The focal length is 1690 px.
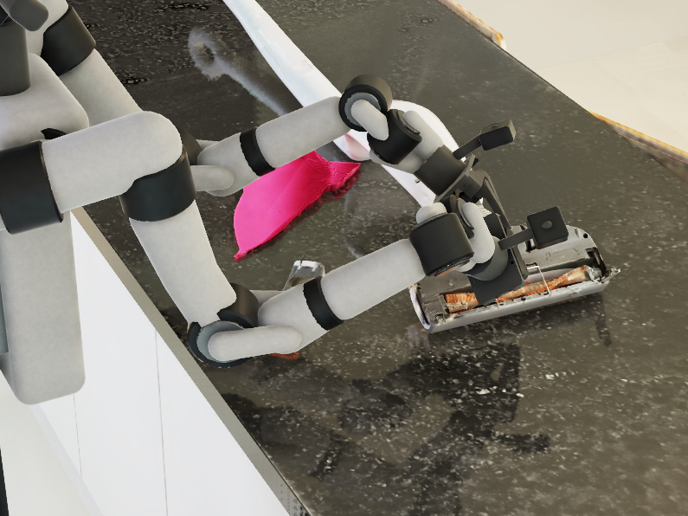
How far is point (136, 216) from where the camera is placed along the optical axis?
192.3 cm

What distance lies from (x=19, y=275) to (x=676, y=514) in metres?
0.820

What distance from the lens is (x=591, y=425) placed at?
2.033 metres

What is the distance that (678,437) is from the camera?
79.29 inches

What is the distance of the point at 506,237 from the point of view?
2096 mm

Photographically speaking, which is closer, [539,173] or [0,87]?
[0,87]

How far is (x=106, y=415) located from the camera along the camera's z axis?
297.9 cm

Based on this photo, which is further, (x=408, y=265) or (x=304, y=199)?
(x=304, y=199)

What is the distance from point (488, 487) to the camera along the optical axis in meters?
1.933

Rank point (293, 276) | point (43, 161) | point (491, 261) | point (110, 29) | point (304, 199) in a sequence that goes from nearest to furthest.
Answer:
point (43, 161), point (491, 261), point (293, 276), point (304, 199), point (110, 29)

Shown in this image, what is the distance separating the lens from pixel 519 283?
82.69 inches

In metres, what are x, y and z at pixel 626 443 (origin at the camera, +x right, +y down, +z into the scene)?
(0.335, 0.219, 2.003)

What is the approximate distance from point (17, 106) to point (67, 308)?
277 mm

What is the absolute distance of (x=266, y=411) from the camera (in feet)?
6.731

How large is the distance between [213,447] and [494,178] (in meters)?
0.580

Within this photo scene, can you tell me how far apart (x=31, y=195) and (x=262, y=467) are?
42.4 centimetres

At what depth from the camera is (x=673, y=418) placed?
2.045 meters

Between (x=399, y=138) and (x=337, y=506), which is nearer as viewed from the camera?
(x=337, y=506)

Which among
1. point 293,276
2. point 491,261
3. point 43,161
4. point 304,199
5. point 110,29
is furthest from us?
point 110,29

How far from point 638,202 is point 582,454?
610 millimetres

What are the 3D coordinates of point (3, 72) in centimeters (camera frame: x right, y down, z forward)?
(-39.4, -21.5, 195.9)

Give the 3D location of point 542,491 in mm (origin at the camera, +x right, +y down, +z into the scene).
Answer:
(226, 266, 1928)

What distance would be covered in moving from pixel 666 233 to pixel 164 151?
850 millimetres
